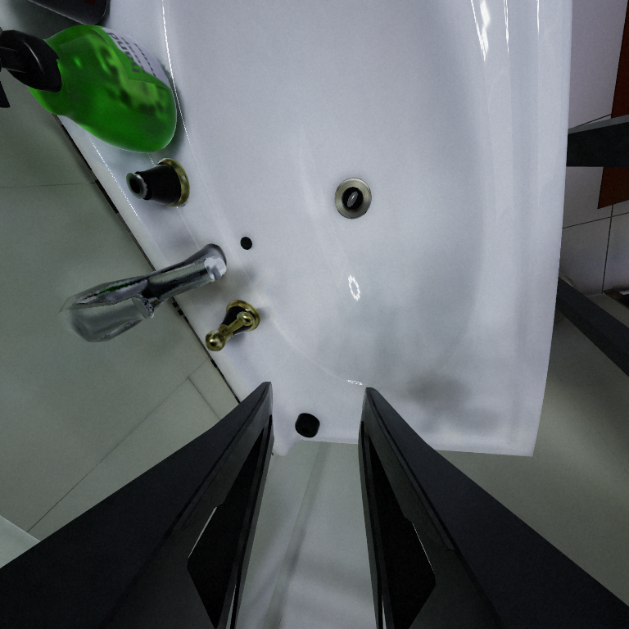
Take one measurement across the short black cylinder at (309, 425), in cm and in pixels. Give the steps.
Physical size ~ 4.9 cm
Edge pixels: (296, 420), (318, 430)
Size in pixels = sqrt((318 - 296)**2 + (430 - 420)**2) = 24 px
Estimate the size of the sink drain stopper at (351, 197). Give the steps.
Physical size ~ 6.5 cm
Edge pixels: (339, 184), (366, 212)
Size in pixels = sqrt((366 - 339)**2 + (212 - 184)**2) = 39 px
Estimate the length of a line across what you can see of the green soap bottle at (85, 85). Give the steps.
Physical size ~ 9.9 cm
Edge pixels: (68, 117), (117, 30)
Size in pixels = sqrt((117 - 68)**2 + (117 - 30)**2) = 100 px
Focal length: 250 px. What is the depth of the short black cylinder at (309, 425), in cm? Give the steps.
Depth = focal length * physical size / size in pixels = 250 * 4.9 / 24 = 51.0 cm
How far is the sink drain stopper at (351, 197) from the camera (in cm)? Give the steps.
Depth = focal length * physical size / size in pixels = 250 * 6.5 / 39 = 41.7 cm
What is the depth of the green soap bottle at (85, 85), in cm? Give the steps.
Depth = focal length * physical size / size in pixels = 250 * 9.9 / 100 = 24.8 cm
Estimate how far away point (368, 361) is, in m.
0.452
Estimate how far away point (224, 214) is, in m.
0.364
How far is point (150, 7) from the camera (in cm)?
26.1
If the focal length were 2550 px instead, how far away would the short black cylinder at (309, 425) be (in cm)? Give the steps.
Depth = focal length * physical size / size in pixels = 2550 * 4.9 / 24 = 520.6 cm
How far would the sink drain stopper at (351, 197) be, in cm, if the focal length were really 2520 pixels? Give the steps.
Depth = focal length * physical size / size in pixels = 2520 * 6.5 / 39 = 420.0 cm
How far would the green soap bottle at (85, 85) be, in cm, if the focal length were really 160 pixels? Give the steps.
Depth = focal length * physical size / size in pixels = 160 * 9.9 / 100 = 15.8 cm
